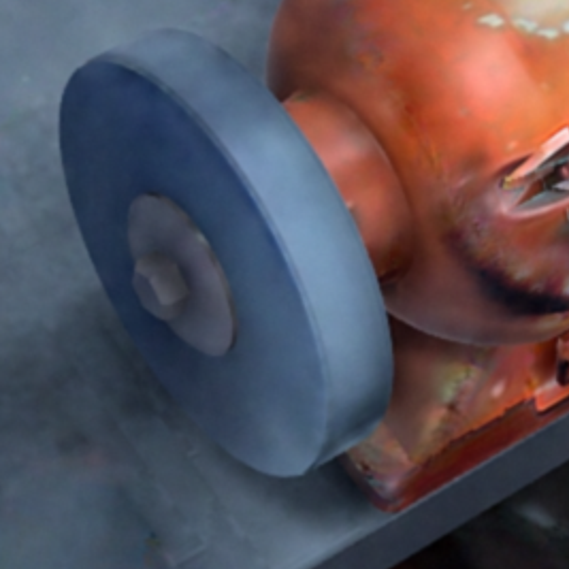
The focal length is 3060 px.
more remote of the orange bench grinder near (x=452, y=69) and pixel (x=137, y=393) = pixel (x=137, y=393)
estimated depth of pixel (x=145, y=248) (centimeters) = 90.7
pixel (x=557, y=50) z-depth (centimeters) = 88.2
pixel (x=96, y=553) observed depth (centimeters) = 99.0
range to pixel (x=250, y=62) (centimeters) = 109.5
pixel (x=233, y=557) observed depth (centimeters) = 99.7
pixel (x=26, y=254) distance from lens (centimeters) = 104.1
